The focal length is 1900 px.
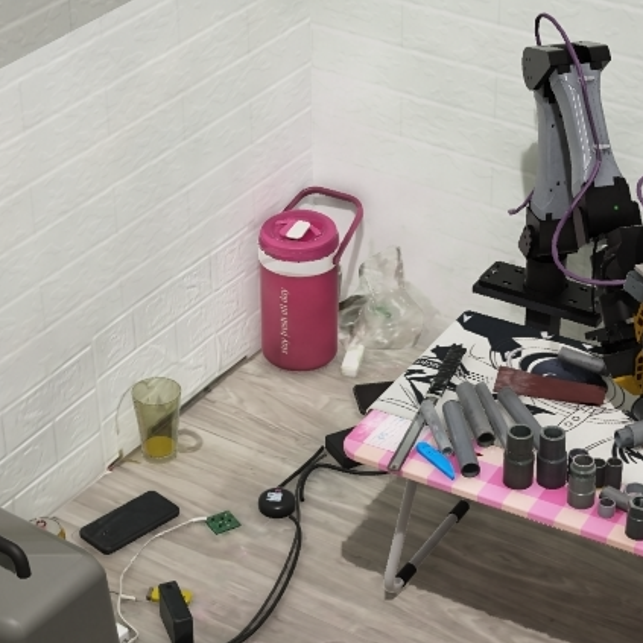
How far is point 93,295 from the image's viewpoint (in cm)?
287.0

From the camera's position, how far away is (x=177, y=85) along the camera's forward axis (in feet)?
9.508

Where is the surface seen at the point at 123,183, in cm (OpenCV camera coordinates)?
(-29.5, -20.7, 285.4)

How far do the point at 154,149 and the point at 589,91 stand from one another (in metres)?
0.679

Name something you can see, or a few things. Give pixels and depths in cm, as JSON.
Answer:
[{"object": "clear plastic bag", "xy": [379, 324], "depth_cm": 330.7}, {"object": "dark grey pipe fitting", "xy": [552, 452], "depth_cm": 247.3}, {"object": "pink water bottle", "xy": [292, 333], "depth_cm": 322.1}, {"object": "long grey pipe", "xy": [479, 415], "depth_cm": 260.0}]

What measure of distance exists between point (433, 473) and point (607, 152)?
0.505 meters

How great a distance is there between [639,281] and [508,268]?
2.029 feet

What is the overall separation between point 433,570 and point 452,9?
877 millimetres

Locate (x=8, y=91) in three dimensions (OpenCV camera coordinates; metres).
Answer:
(-0.421, -0.308, 2.572)

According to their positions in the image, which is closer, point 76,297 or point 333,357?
point 76,297

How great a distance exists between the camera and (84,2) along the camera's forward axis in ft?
8.706

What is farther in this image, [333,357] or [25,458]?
[333,357]

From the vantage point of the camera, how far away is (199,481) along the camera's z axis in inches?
118.60

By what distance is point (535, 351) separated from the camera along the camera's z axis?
2786mm

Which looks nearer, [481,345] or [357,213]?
[481,345]

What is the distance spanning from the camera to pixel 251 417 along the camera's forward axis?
3.160 m

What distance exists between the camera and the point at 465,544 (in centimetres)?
287.6

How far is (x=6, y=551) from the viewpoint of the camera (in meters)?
2.053
